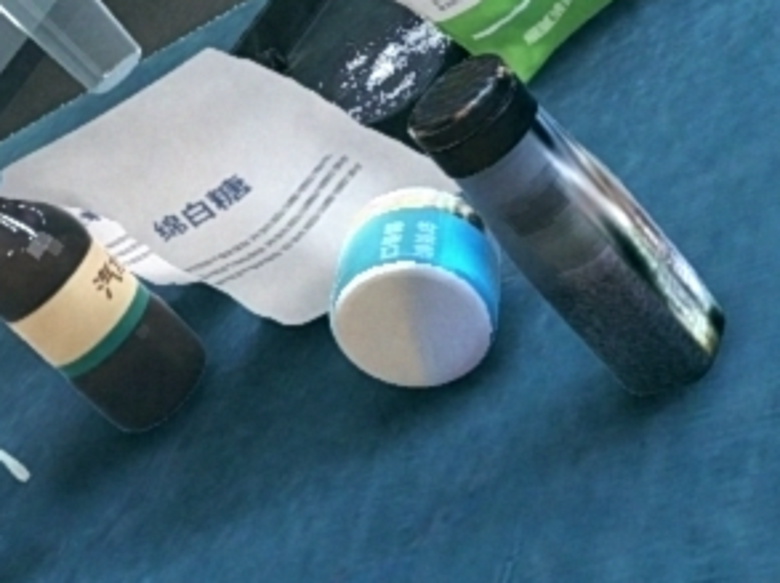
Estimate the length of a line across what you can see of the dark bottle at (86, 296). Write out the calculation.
True span ≈ 5.7 cm
Edge pixels: (34, 351), (119, 263)
Span in the image = √((119 − 34)² + (351 − 263)²) = 122 px
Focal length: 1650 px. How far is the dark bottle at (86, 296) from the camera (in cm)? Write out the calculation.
Depth = focal length × true span / span in the image = 1650 × 5.7 / 122 = 77.1 cm
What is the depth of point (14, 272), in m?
0.766
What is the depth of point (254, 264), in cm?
73.0
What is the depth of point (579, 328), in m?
0.554
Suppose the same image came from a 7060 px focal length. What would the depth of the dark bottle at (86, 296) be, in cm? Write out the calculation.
Depth = focal length × true span / span in the image = 7060 × 5.7 / 122 = 329.9 cm
